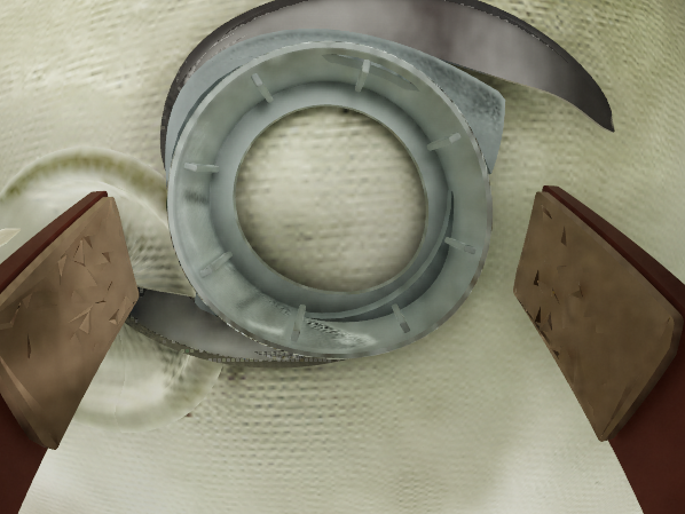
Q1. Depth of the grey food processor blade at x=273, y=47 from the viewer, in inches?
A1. That's 2.7 in.

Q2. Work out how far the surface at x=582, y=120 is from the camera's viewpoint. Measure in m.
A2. Maybe 0.098 m.

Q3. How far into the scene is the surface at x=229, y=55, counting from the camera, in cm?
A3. Its depth is about 6.8 cm.

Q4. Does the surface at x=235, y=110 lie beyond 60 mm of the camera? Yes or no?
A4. yes

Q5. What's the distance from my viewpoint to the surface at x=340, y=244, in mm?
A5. 100 mm or so.

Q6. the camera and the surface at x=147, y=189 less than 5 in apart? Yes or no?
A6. yes

